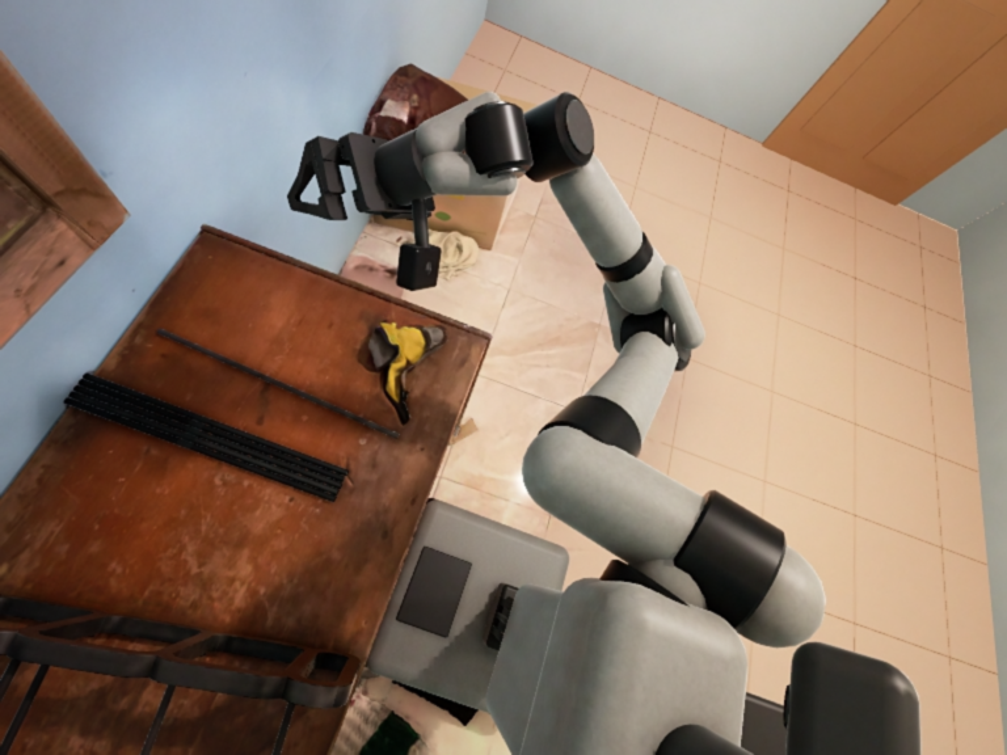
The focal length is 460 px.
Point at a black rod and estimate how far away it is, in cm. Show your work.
Location: (110, 406)
Edge pixels: (69, 393), (338, 492)
Size in pixels = sqrt((338 - 69)^2 + (492 - 393)^2) = 287 px
Real size: about 46.1 cm
Depth = focal length * real size / size in pixels = 460 * 46.1 / 287 = 73.9 cm
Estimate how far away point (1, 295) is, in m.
0.544
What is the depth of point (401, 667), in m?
1.217
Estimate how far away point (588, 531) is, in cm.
39.0
